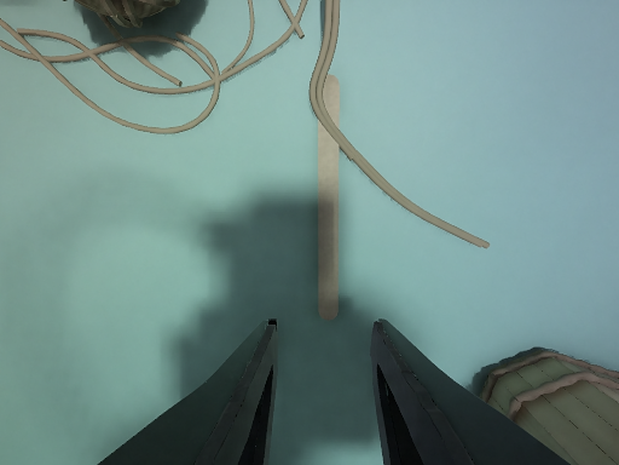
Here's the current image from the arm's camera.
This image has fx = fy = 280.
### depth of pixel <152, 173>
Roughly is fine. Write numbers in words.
Fourteen centimetres

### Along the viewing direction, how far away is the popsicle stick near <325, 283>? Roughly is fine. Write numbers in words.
Thirteen centimetres

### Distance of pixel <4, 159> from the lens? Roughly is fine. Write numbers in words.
Fourteen centimetres

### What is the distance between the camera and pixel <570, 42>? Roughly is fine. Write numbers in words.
Twelve centimetres

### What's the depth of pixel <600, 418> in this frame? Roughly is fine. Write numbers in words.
Ten centimetres

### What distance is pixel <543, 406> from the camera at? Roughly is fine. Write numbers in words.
Eleven centimetres

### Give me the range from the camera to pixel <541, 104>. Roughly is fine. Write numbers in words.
Twelve centimetres

